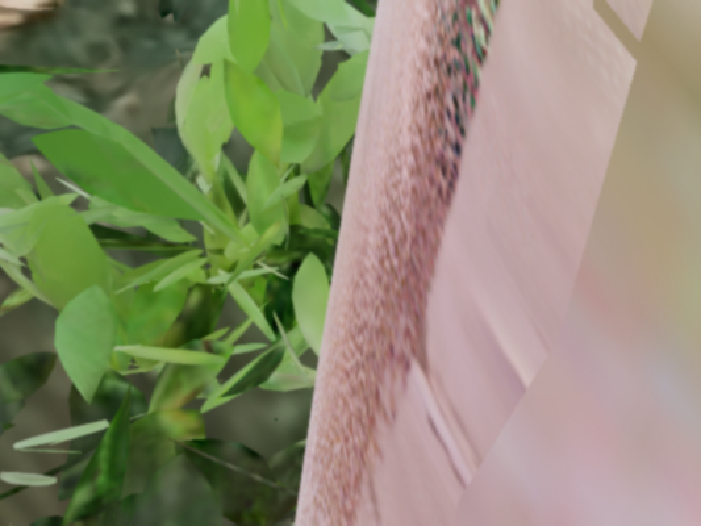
[request] The spot at (395,97) closer than the green weed at (192,492)? Reply YES or NO.
[reply] YES.
[request] For the spot at (434,190) and the spot at (645,1), whose distance to the camera is larger? Answer in a sentence.
[reply] The spot at (434,190), it's more distant.
[request] What's the z-distance of the spot at (504,30) from the camera? Tell me briefly.
[reply] Approximately 19.5 cm.
[request] How much is the distance from the green weed at (192,492) to the spot at (379,310)? Answer in a sentence.
[reply] That's roughly 26.0 cm.
[request] Along the viewing direction, how far away is the spot at (180,119)? Tell me briefly.
[reply] Depth: 52.7 cm.
[request] Say the depth of the spot at (87,516). Tell me briefly.
[reply] Looks like 48.4 cm.
[request] depth of the spot at (379,310)
Answer in a sentence.
[reply] That's 23.7 cm.
